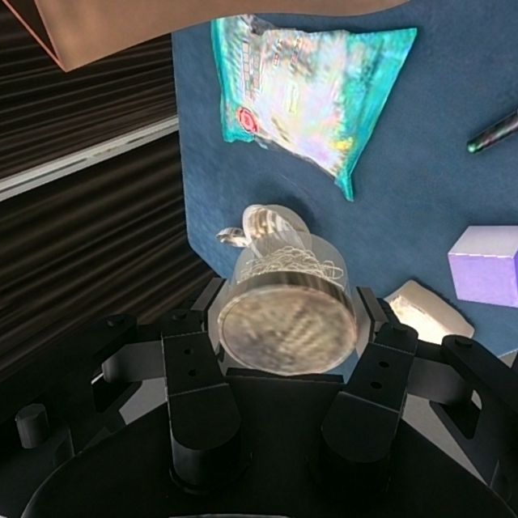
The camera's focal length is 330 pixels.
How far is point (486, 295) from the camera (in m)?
0.287
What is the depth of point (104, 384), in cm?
10.6
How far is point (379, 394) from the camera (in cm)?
7.1
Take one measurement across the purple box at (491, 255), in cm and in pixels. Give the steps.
True size ≈ 7.0 cm
Edges: (491, 226), (491, 303)
Size in the image = 303 - 226 = 77 px
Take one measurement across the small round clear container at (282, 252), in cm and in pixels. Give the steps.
True size ≈ 5.1 cm
Edges: (236, 261), (346, 267)
Size in the image = √((346 - 236)² + (267 - 261)²) = 110 px
